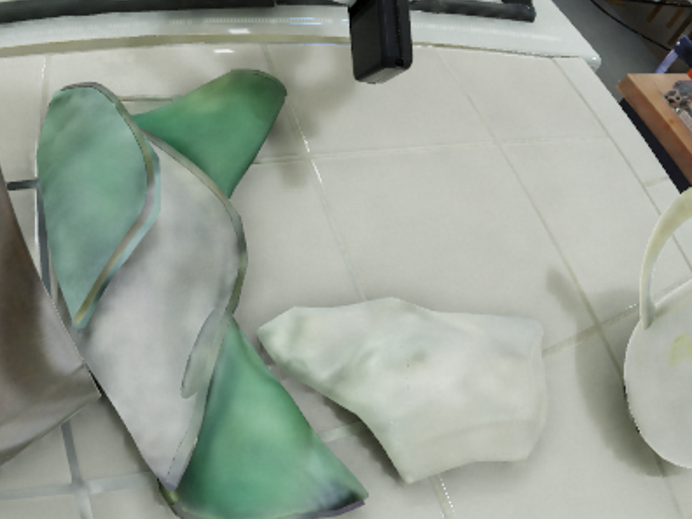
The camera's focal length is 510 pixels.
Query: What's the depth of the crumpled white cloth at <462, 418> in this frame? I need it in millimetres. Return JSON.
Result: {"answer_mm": 149}
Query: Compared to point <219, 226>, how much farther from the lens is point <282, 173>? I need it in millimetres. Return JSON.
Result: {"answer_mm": 38}
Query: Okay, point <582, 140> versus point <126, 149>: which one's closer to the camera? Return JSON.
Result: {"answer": "point <126, 149>"}
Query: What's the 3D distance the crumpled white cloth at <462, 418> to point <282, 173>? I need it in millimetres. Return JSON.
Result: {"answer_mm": 119}
